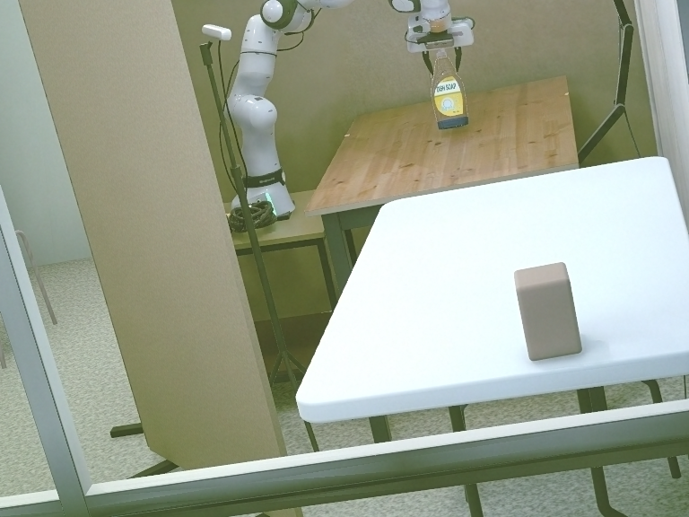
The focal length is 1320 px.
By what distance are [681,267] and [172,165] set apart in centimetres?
131.1

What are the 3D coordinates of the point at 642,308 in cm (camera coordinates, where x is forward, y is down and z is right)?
(233.1, 8.8, 52.7)

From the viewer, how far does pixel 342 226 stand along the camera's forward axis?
3607 millimetres

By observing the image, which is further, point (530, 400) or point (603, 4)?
point (603, 4)

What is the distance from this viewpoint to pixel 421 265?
283.5cm

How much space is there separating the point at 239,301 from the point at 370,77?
1675mm

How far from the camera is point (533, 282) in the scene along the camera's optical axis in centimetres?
218.3

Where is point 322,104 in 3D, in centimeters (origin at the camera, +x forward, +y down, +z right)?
(468.5, -54.7, -7.8)

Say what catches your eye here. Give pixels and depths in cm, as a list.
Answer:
- taupe rectangular block [541,293]: 217.1 cm
- dish soap bottle [450,87]: 401.3 cm
- panel [170,256]: 343.0 cm

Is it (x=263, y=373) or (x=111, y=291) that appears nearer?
(x=263, y=373)

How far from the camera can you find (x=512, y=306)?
2.480m

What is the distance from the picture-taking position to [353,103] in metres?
4.676

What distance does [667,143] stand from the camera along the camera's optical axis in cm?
419.0

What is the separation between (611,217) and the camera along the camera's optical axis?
2.857 meters

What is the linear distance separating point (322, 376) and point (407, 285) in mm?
433

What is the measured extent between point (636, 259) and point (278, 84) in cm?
233.2

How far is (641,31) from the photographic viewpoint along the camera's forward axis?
4441mm

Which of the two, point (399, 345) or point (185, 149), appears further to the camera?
point (185, 149)
